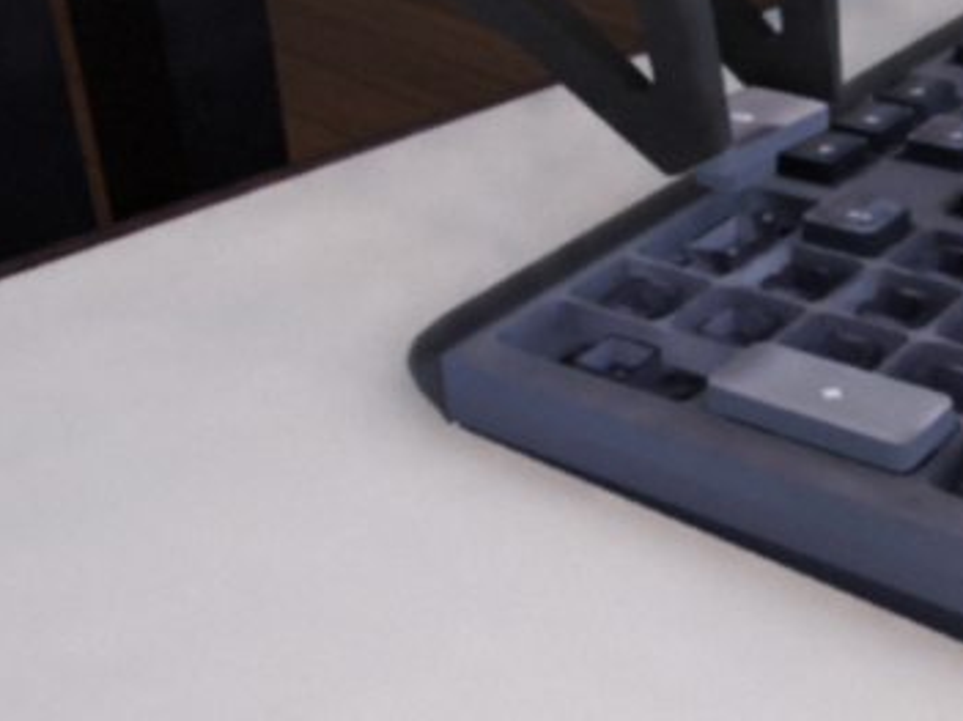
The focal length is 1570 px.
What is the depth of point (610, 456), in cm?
23.8
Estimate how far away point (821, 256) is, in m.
0.28
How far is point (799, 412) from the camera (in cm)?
22.3
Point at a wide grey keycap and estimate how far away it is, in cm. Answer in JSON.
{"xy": [821, 415], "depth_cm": 22.2}
